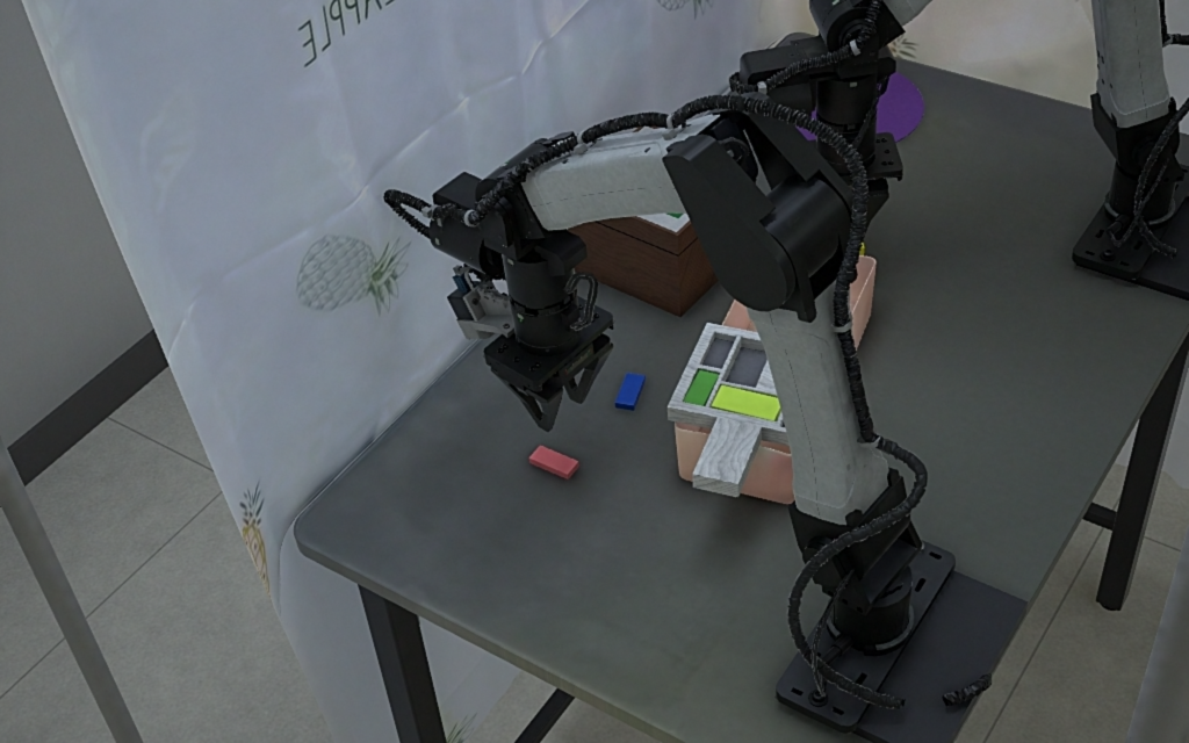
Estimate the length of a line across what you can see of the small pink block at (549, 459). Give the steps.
Actual size ~ 4.4 cm
Endpoints: (533, 453), (575, 471)
Size in pixels = sqrt((575 - 533)**2 + (471 - 453)**2) = 46 px
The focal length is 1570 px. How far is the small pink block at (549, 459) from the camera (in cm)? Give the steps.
Depth = focal length * actual size / size in pixels = 1570 * 4.4 / 46 = 150.2 cm
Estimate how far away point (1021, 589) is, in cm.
131.6
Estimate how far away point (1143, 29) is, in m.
1.456
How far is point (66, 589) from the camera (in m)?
1.309
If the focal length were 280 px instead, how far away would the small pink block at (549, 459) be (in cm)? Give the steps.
Depth = focal length * actual size / size in pixels = 280 * 4.4 / 46 = 26.8 cm
